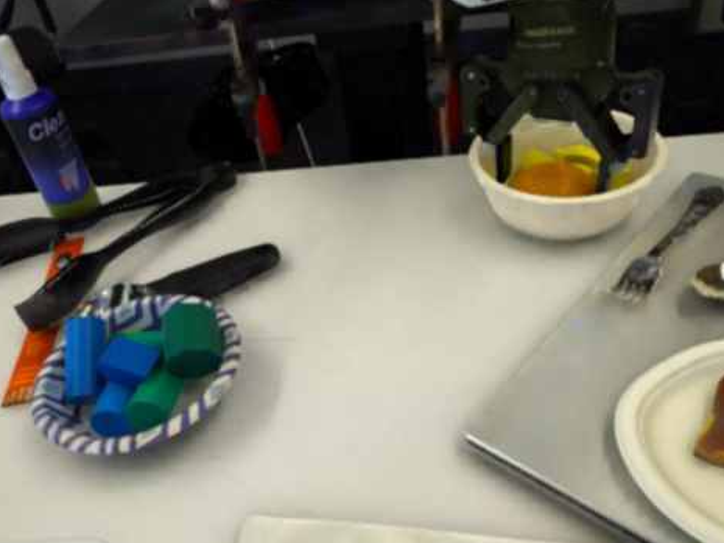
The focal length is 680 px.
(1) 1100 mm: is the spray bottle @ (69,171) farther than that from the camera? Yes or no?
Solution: no
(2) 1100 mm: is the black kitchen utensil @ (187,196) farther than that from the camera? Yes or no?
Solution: no
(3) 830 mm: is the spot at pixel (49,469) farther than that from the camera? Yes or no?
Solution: no
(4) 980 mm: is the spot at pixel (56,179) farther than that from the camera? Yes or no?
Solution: no
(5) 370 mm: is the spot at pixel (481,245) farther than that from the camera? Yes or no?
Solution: yes
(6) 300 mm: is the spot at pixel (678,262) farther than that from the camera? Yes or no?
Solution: yes
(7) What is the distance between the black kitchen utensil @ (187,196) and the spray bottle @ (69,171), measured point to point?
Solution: Around 116 mm, point to point.
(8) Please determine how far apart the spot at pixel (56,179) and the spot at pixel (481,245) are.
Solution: Best guess: 407 mm.
